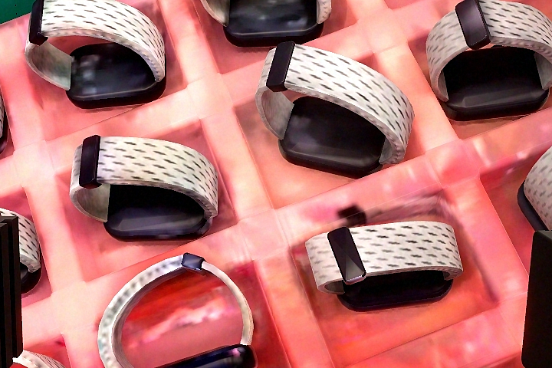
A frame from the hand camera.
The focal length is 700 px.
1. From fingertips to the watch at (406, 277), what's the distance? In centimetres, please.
21.3cm
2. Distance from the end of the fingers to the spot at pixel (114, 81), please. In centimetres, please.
27.1cm
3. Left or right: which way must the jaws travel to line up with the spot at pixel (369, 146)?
right
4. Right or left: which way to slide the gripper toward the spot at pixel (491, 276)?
right
